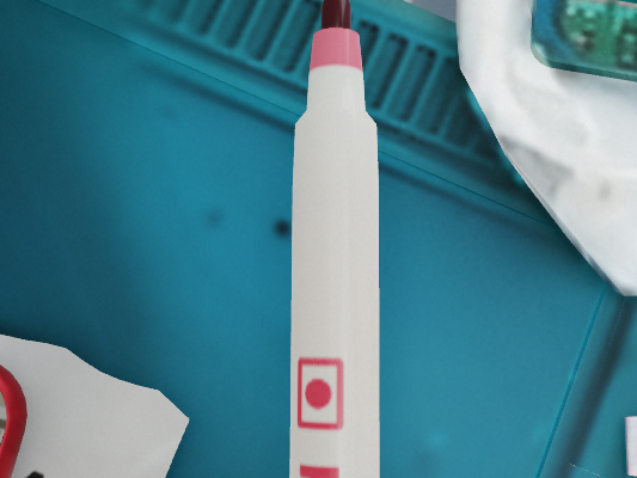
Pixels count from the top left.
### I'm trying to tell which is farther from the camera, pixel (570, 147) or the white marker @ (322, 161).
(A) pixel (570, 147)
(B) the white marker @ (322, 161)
(A) pixel (570, 147)

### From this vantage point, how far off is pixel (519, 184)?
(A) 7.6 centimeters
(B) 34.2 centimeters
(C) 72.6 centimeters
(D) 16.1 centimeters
(D) 16.1 centimeters

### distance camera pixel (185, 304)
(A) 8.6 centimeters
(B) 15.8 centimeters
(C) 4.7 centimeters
(B) 15.8 centimeters

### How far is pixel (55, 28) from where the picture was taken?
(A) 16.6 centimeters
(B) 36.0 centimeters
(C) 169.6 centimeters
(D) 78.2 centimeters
(A) 16.6 centimeters

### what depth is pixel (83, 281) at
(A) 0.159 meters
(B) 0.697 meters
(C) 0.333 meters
(A) 0.159 meters

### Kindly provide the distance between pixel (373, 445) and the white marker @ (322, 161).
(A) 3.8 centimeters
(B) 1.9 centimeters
(A) 3.8 centimeters

